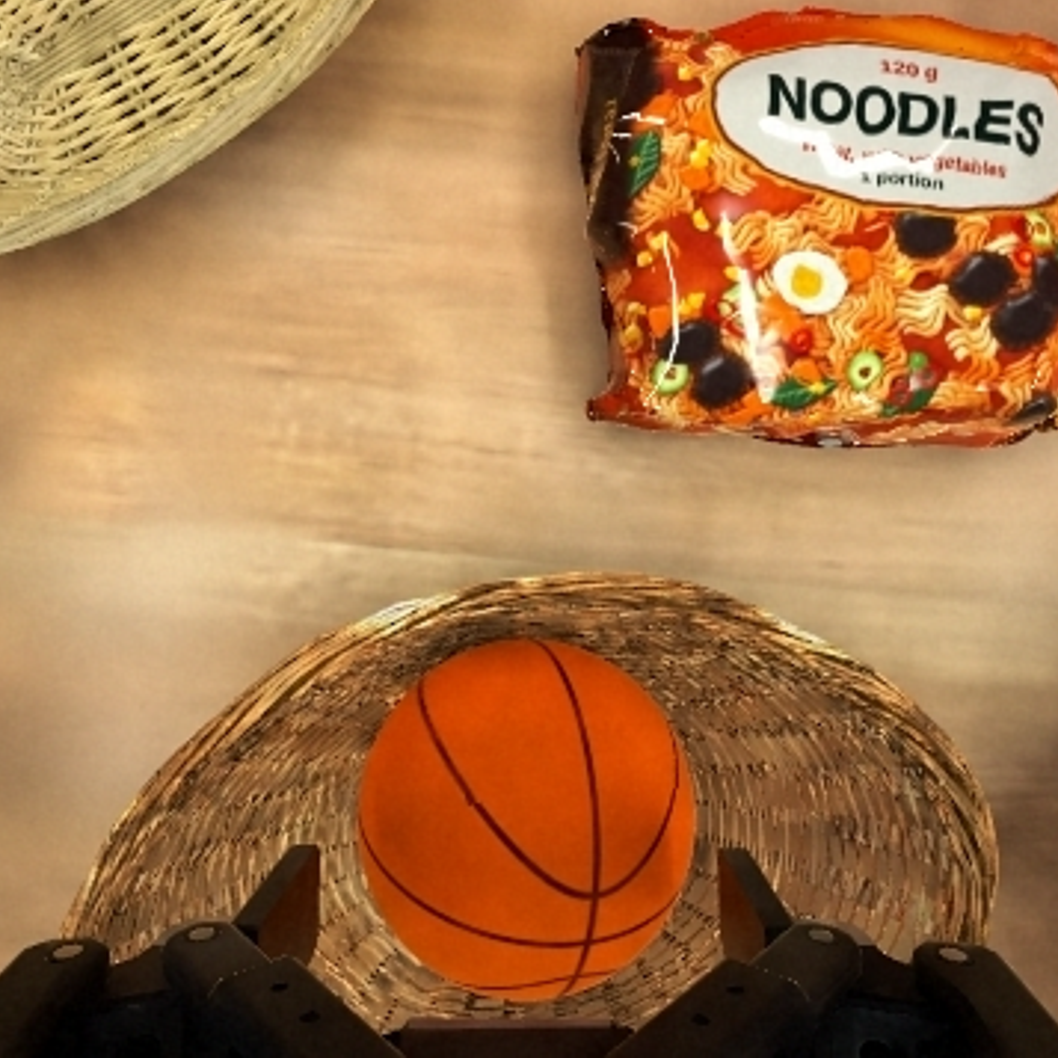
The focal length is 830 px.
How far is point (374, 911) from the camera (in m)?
0.265
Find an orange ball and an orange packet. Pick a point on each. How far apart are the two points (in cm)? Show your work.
Orange ball: pixel (523, 857), depth ~ 18.1 cm
Orange packet: pixel (846, 223), depth ~ 23.0 cm
Offset in the image plane ~ 17.7 cm
Depth offset = 23.0 - 18.1 = 4.9 cm
Total distance = sqrt(offset in the image plane**2 + depth offset**2) = sqrt(17.7**2 + 4.9**2) = 18.4 cm
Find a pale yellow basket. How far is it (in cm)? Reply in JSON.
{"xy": [25, 81], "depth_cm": 27.7}
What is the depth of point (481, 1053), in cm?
10.9
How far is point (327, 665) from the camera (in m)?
0.207
